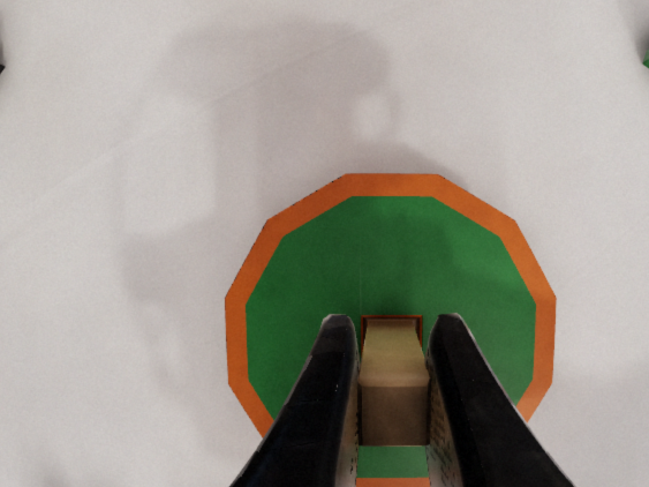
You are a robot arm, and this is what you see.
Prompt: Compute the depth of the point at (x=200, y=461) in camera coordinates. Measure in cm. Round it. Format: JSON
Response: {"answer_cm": 18}

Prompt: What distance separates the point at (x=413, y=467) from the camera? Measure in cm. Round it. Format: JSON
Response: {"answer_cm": 12}

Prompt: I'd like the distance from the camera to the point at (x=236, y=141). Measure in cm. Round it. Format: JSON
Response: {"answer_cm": 18}

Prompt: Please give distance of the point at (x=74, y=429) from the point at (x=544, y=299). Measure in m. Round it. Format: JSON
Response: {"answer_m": 0.20}

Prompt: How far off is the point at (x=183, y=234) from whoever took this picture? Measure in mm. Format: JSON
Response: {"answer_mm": 180}

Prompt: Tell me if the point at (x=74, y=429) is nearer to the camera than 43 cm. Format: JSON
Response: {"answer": true}

